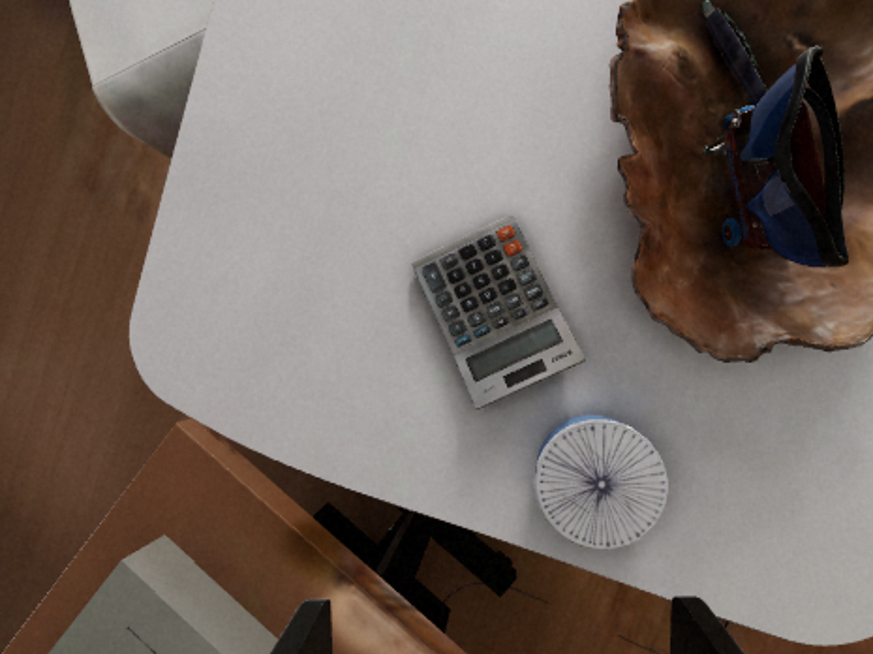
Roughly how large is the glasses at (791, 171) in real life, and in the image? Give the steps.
Actual span ~ 12.0 cm
Edge pixels: (787, 71), (795, 263)
Span in the image = sqrt((795 - 787)**2 + (263 - 71)**2) = 192 px
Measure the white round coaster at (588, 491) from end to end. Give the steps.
Actual span ~ 10.2 cm
Edge pixels: (535, 483), (667, 483)
Span in the image = 667 - 535 = 132 px
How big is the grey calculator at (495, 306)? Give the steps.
Actual span ~ 13.8 cm
Edge pixels: (464, 236), (531, 385)
Span in the image = sqrt((531 - 464)**2 + (385 - 236)**2) = 163 px
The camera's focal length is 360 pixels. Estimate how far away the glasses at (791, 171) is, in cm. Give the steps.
Distance from the camera = focal length * actual span / span in the image = 360 * 12.0 / 192 = 22.5 cm
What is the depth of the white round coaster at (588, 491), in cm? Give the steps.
Distance from the camera = focal length * actual span / span in the image = 360 * 10.2 / 132 = 27.8 cm
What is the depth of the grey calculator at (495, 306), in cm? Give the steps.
Distance from the camera = focal length * actual span / span in the image = 360 * 13.8 / 163 = 30.5 cm
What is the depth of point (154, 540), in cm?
33.7
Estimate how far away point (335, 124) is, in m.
0.334
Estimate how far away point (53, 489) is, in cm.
117.8
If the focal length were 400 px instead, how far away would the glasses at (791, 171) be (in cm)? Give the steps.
Distance from the camera = focal length * actual span / span in the image = 400 * 12.0 / 192 = 25.0 cm
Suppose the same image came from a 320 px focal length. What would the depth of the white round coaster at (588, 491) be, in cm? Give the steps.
Distance from the camera = focal length * actual span / span in the image = 320 * 10.2 / 132 = 24.7 cm
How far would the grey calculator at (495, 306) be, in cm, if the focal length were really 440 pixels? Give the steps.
Distance from the camera = focal length * actual span / span in the image = 440 * 13.8 / 163 = 37.3 cm
